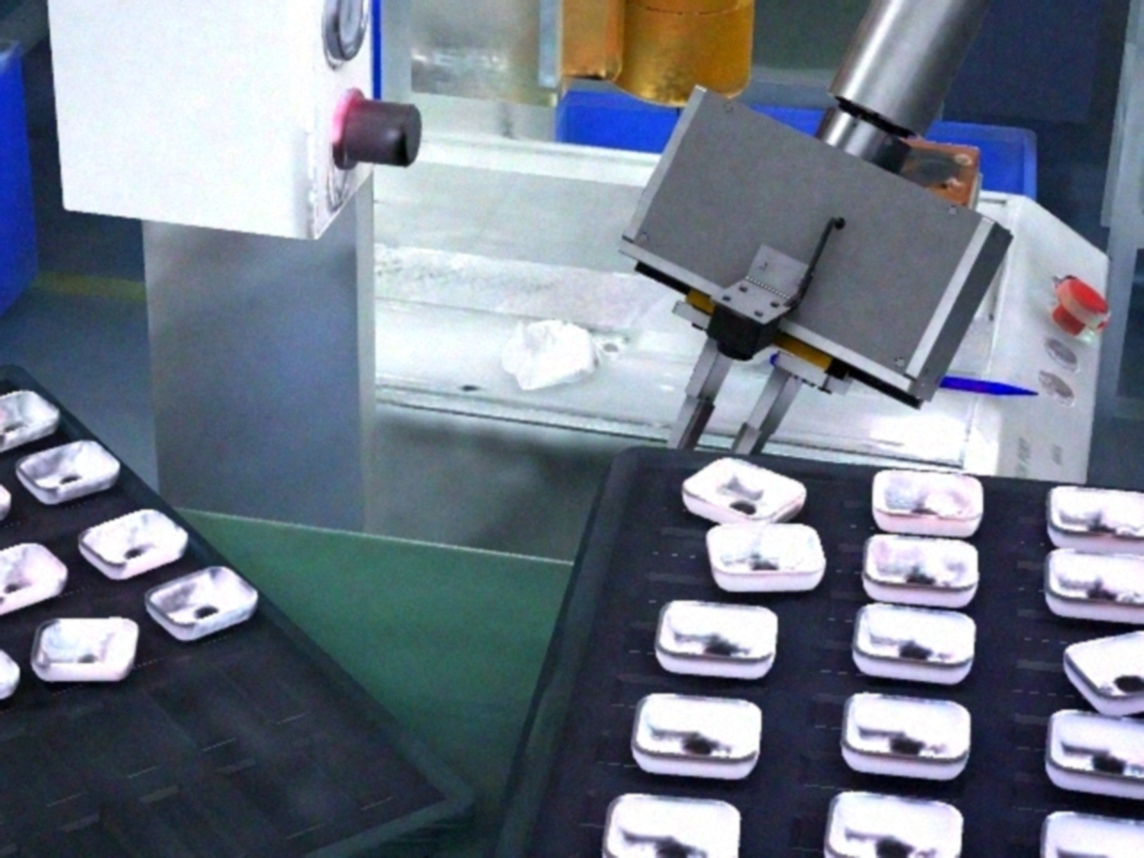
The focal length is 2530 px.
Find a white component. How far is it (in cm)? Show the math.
Location: (917, 496)
Edge pixels: (872, 499), (983, 507)
Size in the image = sqrt((983 - 872)**2 + (507 - 499)**2) = 111 px
Real size ~ 4.3 cm
Depth = focal length * real size / size in the image = 2530 * 4.3 / 111 = 98.0 cm
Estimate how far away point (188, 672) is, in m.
1.062
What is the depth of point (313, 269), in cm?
120.7
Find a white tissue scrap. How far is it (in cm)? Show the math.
Location: (547, 349)
Edge pixels: (502, 359), (595, 341)
Size in the image = sqrt((595 - 502)**2 + (359 - 341)**2) = 95 px
Real size ~ 4.9 cm
Depth = focal length * real size / size in the image = 2530 * 4.9 / 95 = 130.5 cm
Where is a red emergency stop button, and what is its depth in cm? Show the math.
Location: (1096, 313)
Edge pixels: (1057, 287), (1098, 328)
Size in the image = sqrt((1098 - 1057)**2 + (328 - 287)**2) = 58 px
Real size ~ 3.2 cm
Depth = focal length * real size / size in the image = 2530 * 3.2 / 58 = 139.6 cm
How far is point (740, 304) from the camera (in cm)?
108.4
